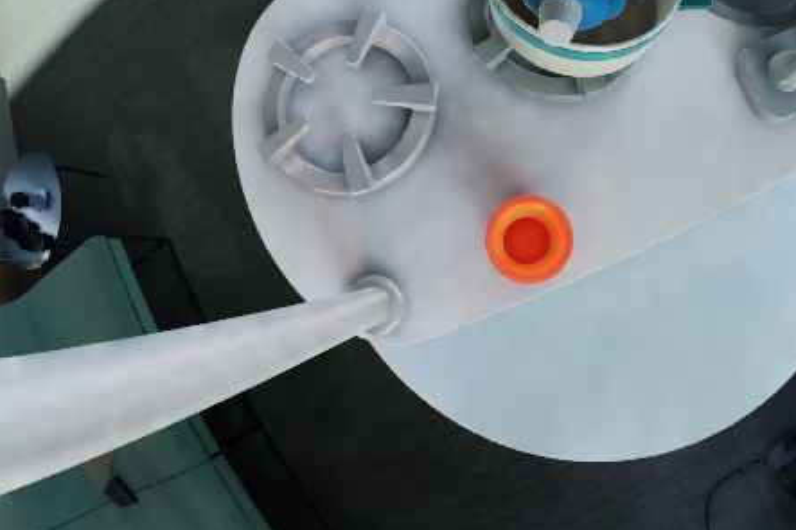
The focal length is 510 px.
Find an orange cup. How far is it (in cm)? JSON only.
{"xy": [512, 245], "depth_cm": 33.7}
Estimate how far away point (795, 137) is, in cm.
31.2
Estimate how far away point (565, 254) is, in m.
0.277
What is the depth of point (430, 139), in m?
0.357
